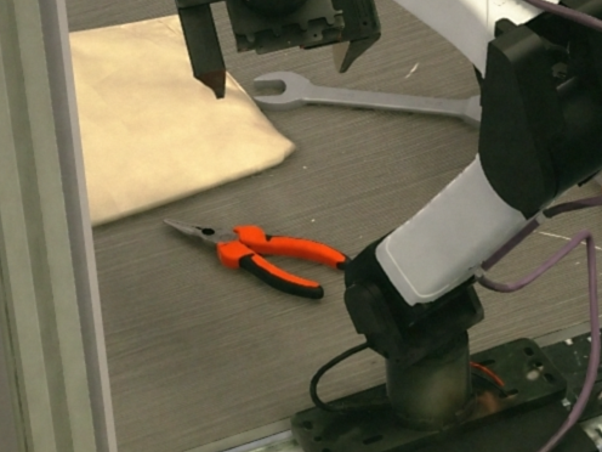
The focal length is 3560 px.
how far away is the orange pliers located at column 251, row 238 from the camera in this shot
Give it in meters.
2.82 m.
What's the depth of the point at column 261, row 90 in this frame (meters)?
3.01 m.
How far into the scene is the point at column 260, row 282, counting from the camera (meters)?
2.79 m.
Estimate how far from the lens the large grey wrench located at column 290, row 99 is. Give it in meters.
2.98 m.
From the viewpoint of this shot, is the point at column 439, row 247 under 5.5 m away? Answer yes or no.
Yes.
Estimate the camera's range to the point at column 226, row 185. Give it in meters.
2.90 m.
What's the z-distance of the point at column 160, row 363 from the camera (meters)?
2.72 m.
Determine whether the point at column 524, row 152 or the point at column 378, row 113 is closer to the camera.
The point at column 524, row 152.
